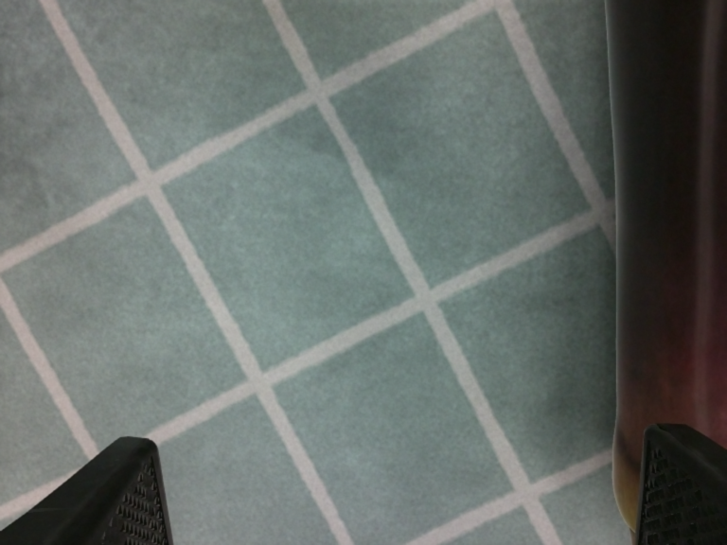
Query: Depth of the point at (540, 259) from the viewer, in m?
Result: About 0.165 metres.
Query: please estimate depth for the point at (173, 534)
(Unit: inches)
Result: About 7.0 inches.
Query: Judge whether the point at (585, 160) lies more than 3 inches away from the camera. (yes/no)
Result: Yes.
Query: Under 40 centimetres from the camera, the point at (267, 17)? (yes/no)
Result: Yes.
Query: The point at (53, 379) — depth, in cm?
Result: About 17.4 centimetres.
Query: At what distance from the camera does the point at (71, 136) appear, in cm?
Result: About 16.5 centimetres.
